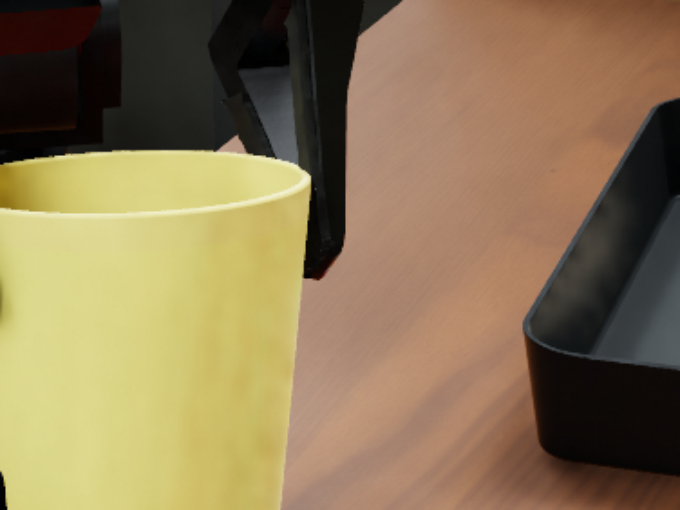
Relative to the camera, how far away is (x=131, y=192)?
1.827ft

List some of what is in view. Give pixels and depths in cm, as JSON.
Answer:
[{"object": "yellow cup", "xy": [127, 335], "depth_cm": 49.2}]

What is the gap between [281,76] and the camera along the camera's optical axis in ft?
1.86

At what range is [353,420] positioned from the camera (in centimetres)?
87.0

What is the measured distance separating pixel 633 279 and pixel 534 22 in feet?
1.13

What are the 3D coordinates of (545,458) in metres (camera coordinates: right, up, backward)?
(0.069, -0.068, -0.842)

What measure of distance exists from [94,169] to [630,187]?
46.0 cm

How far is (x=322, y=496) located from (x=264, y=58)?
0.922ft

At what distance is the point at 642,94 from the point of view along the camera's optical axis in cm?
118.5

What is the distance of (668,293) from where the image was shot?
96.1cm

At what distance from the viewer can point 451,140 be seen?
1.13 meters

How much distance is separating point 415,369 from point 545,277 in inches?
3.90

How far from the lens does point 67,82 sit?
0.79 metres

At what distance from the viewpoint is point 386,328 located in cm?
94.2

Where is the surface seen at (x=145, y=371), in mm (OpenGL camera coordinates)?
(-38, -23, -494)

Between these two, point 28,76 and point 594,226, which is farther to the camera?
point 594,226
